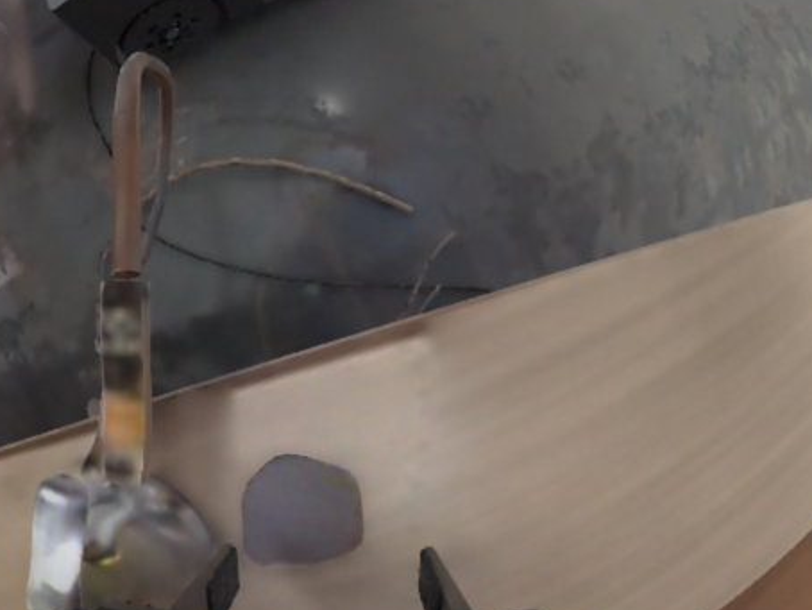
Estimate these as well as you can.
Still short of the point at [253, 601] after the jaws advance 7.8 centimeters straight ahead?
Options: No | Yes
No
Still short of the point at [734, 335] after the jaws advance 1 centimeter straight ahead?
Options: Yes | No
Yes
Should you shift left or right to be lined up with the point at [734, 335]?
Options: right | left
right
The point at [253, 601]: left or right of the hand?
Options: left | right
left
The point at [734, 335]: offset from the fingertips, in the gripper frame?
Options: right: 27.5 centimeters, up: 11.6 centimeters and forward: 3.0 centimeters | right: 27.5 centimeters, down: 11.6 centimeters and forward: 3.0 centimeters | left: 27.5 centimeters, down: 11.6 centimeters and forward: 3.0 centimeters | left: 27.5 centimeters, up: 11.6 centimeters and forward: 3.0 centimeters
right: 27.5 centimeters, up: 11.6 centimeters and forward: 3.0 centimeters
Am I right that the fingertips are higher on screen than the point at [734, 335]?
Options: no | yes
no
